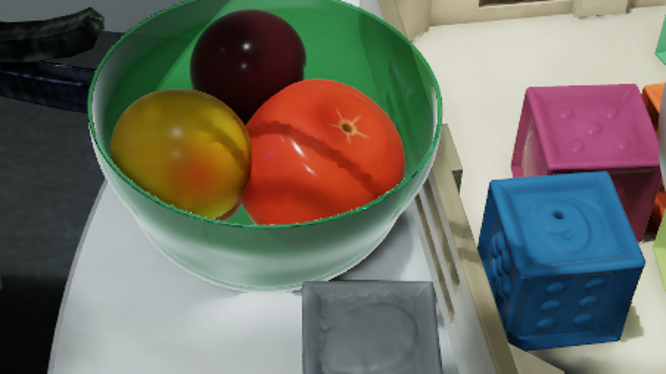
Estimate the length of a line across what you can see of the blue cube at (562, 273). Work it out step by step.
True span ≈ 7.5 cm
Edge pixels: (553, 175), (570, 345)
Apparent span = sqrt((570 - 553)^2 + (345 - 175)^2) = 171 px
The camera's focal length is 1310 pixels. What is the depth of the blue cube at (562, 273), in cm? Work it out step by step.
Depth = focal length * true span / apparent span = 1310 * 7.5 / 171 = 57.5 cm
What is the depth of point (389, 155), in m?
0.57
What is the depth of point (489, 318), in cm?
52.3
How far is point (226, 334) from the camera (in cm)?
58.2
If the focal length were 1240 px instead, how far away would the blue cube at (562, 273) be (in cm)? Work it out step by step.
Depth = focal length * true span / apparent span = 1240 * 7.5 / 171 = 54.4 cm
